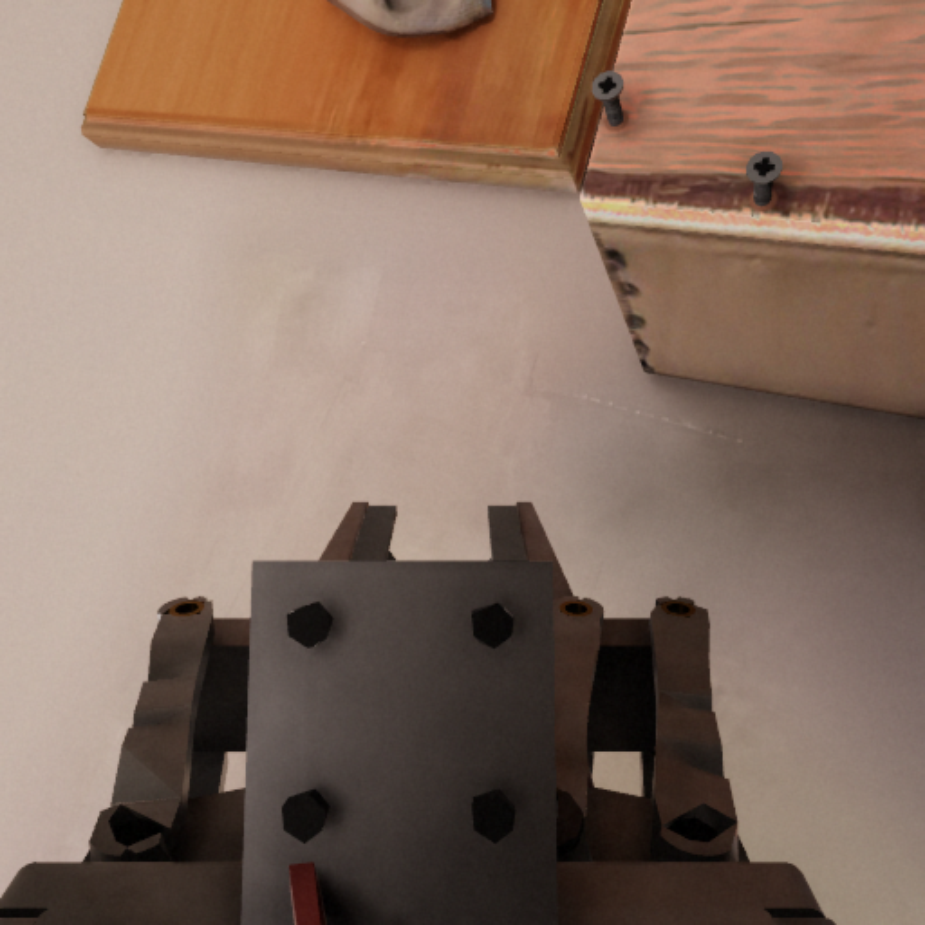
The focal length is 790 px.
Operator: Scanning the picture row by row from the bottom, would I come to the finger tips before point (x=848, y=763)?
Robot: No.
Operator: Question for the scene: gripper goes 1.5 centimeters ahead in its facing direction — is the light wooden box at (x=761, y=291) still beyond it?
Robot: Yes.
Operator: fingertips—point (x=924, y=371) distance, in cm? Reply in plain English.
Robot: Distance is 16.0 centimeters.
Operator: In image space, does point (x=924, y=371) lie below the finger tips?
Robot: No.
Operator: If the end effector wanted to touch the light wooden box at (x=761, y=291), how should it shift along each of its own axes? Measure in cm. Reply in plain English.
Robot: The gripper should go 8.9 centimeters right, 6.3 centimeters up and 2.8 centimeters forward.
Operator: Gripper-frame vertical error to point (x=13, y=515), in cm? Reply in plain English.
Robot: For the arm to point straight at point (x=13, y=515), its up/down shift in the end effector's frame is 7.2 centimeters down.
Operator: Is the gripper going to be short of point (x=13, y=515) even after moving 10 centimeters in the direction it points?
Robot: Yes.
